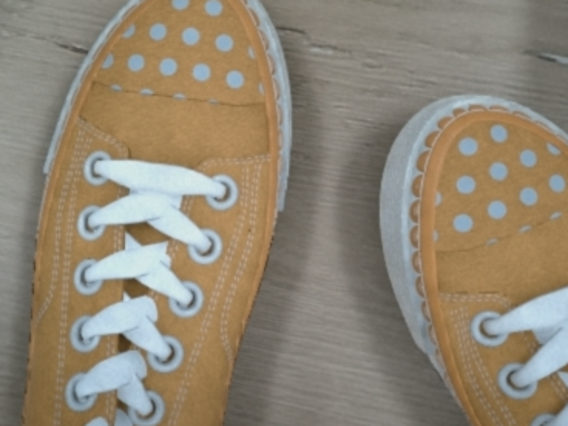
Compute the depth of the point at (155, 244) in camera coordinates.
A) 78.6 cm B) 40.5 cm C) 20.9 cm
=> C
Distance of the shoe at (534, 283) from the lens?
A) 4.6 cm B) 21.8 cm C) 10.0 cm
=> B
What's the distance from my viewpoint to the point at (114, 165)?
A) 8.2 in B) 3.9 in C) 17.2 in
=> A
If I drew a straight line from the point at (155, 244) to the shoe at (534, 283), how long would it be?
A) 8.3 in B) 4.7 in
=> B
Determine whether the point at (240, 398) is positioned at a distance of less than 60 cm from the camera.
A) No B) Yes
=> B
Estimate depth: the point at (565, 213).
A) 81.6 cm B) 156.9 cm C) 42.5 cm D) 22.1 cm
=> D
